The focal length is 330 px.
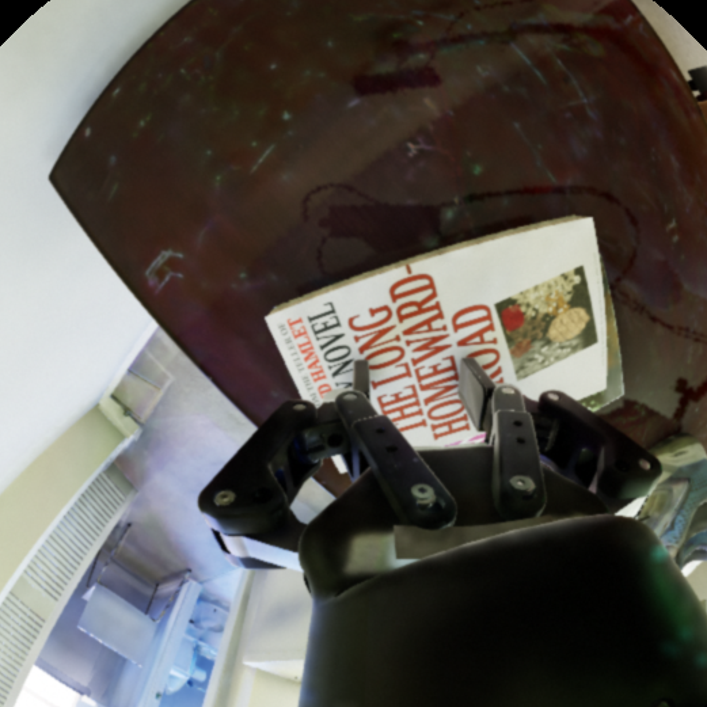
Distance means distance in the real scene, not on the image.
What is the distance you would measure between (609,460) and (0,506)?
1.322m

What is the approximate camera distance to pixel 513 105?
149mm

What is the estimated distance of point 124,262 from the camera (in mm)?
197

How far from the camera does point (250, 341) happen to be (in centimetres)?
21.6

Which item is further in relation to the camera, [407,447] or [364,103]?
[364,103]

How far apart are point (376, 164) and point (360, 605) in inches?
7.80

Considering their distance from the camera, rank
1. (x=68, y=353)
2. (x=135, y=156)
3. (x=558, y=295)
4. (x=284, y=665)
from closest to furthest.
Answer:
1. (x=558, y=295)
2. (x=135, y=156)
3. (x=68, y=353)
4. (x=284, y=665)

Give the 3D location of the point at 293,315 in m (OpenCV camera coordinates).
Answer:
(-0.029, -0.019, 0.160)

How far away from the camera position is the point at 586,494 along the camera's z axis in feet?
0.222

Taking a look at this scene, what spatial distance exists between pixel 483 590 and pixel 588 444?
93 millimetres

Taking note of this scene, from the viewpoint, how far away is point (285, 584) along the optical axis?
108.9 cm

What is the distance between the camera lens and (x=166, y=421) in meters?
1.196

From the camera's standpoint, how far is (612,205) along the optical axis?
16.5 centimetres

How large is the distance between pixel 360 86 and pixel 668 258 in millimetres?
255

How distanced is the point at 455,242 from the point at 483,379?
92mm

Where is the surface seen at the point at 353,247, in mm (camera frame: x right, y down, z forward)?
(0, -63, 191)

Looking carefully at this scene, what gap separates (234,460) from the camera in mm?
88

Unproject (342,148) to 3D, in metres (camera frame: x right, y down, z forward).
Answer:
(-0.006, -0.120, 0.169)

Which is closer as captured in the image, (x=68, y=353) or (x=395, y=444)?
(x=395, y=444)

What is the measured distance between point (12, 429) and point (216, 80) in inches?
32.84

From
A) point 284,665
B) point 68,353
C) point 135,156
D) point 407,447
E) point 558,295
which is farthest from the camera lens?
point 284,665

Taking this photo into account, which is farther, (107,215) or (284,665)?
(284,665)

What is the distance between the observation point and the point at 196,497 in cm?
135.8
